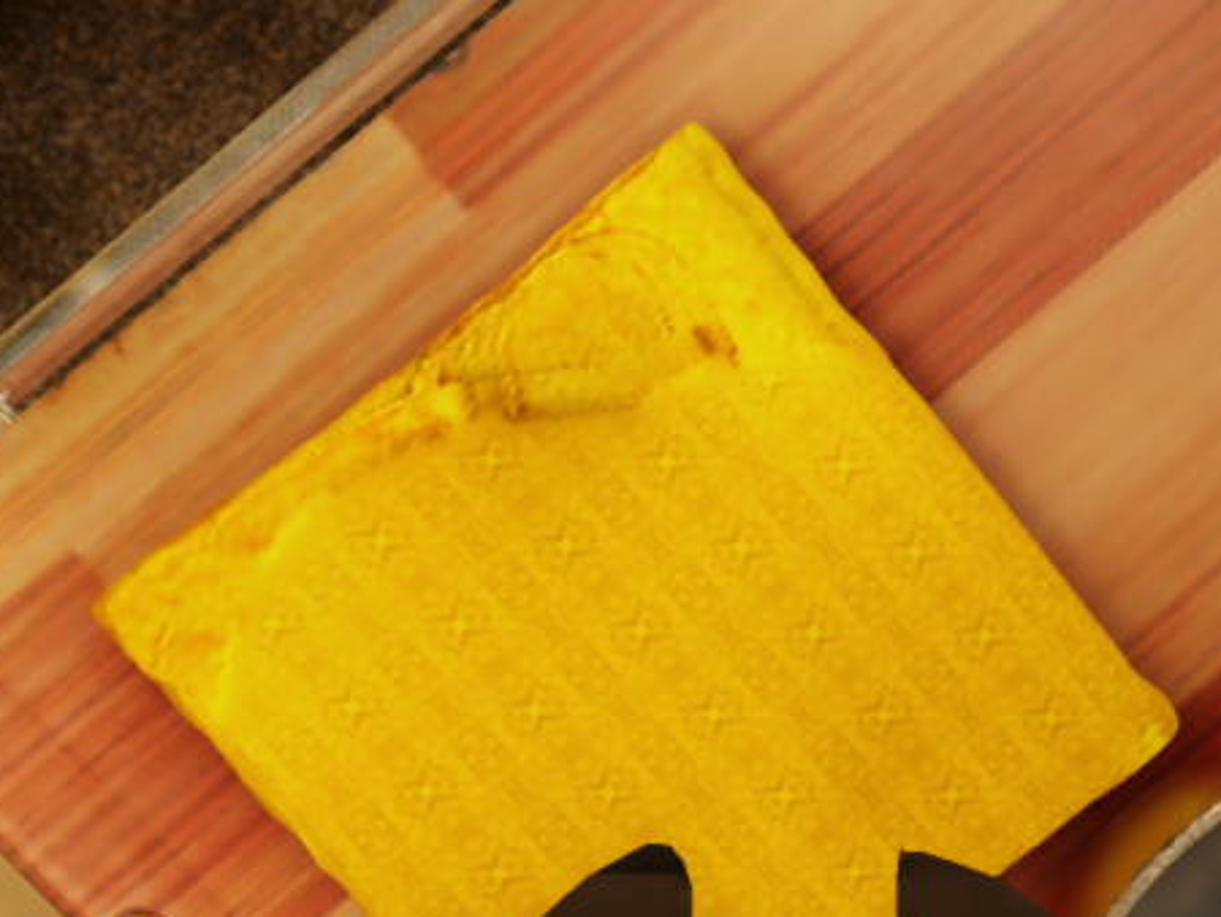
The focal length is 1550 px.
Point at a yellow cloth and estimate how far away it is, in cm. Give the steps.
Position in the image: (668, 427)
Edge pixels: (350, 897), (941, 421)
Size in pixels = √((941 - 350)² + (897 - 421)²) = 759 px
True size ≈ 10.1 cm
Distance from the camera = focal length × true size / size in pixels = 1550 × 10.1 / 759 = 20.6 cm
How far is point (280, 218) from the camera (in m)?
0.20
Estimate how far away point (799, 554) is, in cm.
21.0
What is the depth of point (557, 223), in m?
0.21
